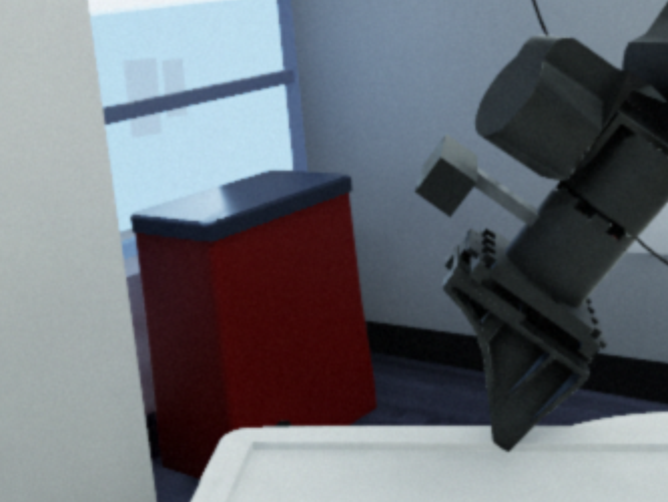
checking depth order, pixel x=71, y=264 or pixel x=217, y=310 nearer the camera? pixel x=71, y=264
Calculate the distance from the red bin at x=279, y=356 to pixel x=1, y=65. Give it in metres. 1.00 metres
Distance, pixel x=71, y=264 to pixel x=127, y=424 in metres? 0.35 metres
